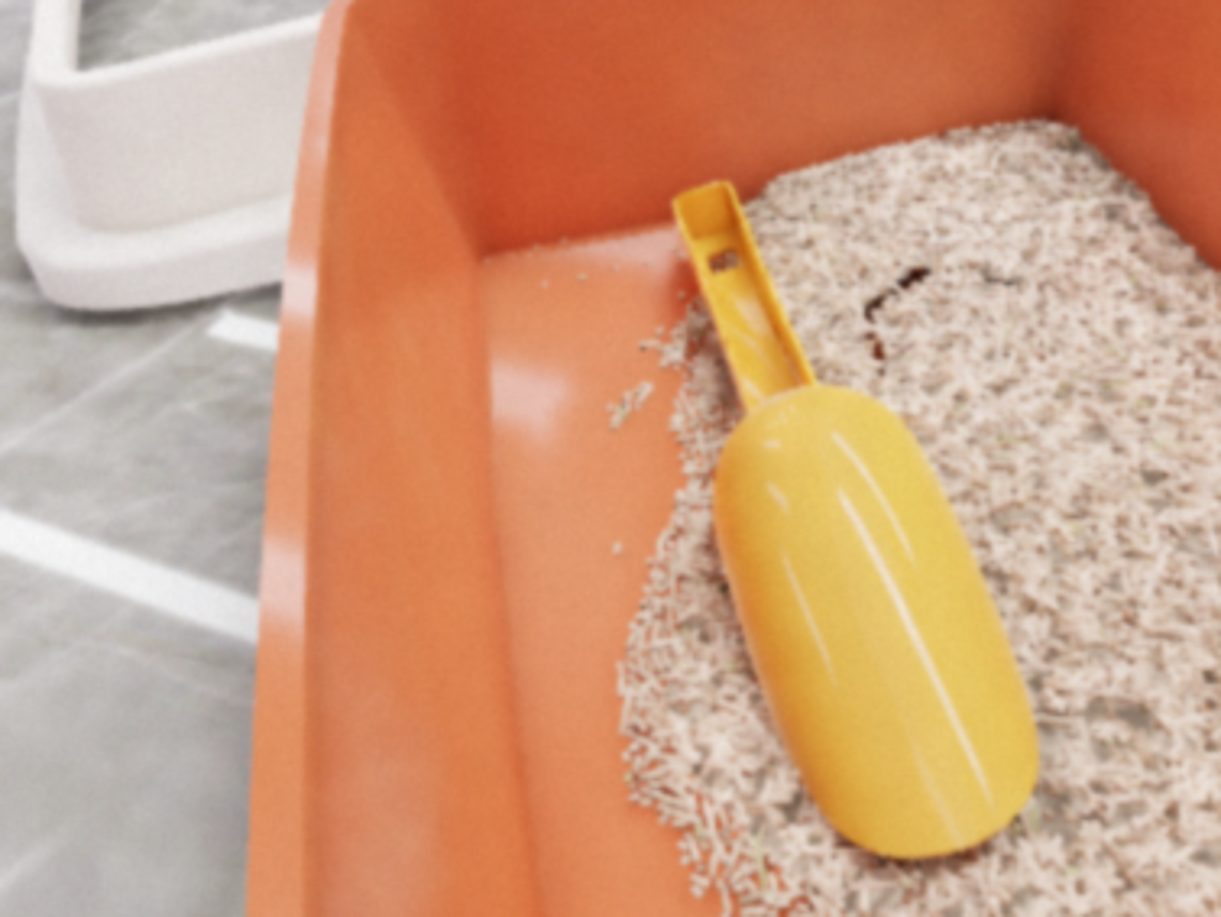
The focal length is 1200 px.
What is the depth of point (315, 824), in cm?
16.1
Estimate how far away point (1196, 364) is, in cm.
33.6
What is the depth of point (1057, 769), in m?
0.260
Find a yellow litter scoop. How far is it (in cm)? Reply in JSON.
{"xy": [795, 516], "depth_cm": 27.2}
